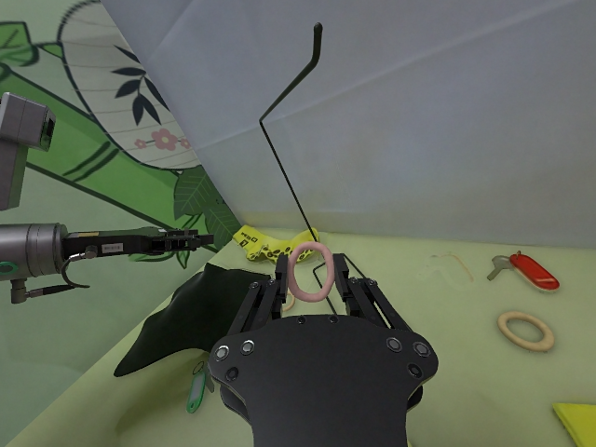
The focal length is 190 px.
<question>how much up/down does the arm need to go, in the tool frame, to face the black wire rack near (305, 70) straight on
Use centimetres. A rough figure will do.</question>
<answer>up: 12 cm</answer>
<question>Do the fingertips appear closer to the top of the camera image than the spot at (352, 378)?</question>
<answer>yes</answer>
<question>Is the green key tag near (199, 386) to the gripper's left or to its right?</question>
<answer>left</answer>
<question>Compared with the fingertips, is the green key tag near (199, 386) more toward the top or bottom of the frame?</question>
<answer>bottom</answer>
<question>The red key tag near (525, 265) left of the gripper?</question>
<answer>no</answer>
